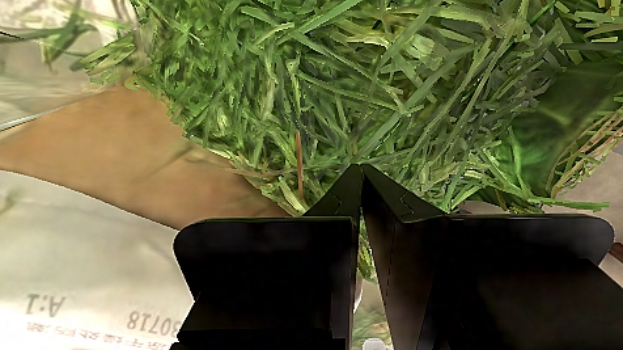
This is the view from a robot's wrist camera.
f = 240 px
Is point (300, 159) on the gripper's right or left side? left
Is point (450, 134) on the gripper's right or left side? right
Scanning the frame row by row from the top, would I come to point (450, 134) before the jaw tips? yes
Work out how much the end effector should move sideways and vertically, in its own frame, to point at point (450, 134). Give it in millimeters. right 92; down 20
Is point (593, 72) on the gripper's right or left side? right
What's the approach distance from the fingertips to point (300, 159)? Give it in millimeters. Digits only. 104
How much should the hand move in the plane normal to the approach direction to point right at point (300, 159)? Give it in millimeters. left 45; down 42
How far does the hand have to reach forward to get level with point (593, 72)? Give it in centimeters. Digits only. 14.9
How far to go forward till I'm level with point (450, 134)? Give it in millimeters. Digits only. 106
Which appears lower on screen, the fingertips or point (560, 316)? point (560, 316)
